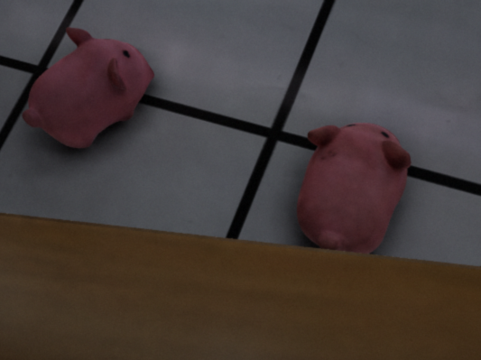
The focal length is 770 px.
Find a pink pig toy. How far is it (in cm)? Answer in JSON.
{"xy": [356, 196], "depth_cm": 23.3}
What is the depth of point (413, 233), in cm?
25.1
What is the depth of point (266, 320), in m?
0.082
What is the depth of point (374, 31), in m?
0.288
